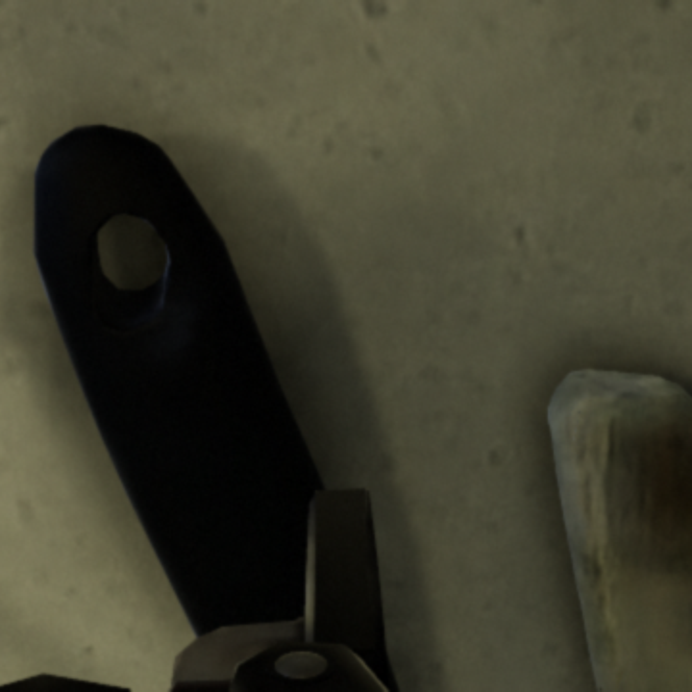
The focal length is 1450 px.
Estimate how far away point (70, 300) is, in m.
0.20
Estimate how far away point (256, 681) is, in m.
0.12
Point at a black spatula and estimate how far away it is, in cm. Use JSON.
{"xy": [150, 383], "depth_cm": 20.2}
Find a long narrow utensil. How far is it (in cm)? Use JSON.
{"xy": [685, 562], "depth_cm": 22.5}
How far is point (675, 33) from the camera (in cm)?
21.3
